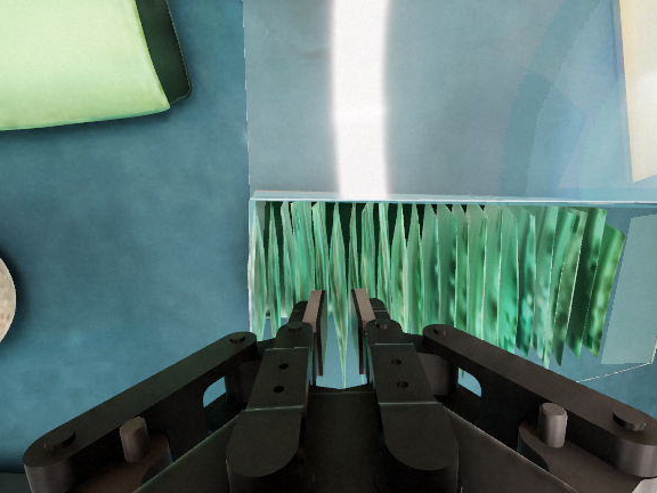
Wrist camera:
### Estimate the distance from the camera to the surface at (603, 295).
7.9 inches

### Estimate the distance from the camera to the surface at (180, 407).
3.4 inches

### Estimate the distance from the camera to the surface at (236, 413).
4.0 inches

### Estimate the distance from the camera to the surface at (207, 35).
7.8 inches

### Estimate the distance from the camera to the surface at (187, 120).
8.1 inches

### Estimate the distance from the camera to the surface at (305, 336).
4.3 inches

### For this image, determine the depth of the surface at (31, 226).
8.0 inches

